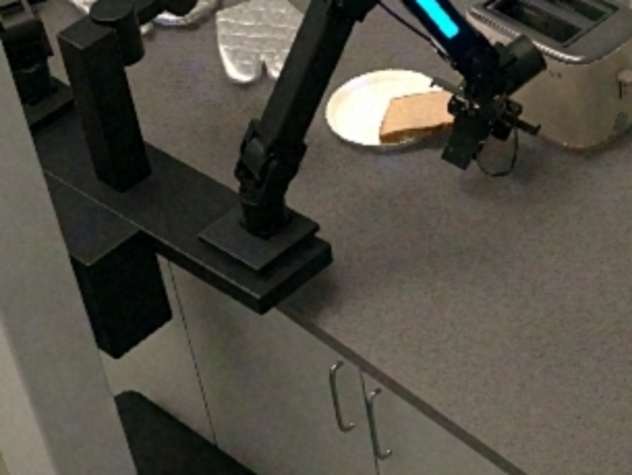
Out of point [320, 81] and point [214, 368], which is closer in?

Point [320, 81].

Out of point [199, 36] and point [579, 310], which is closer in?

Point [579, 310].

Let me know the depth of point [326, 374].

2.6 m.

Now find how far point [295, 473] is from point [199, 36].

0.7 m.

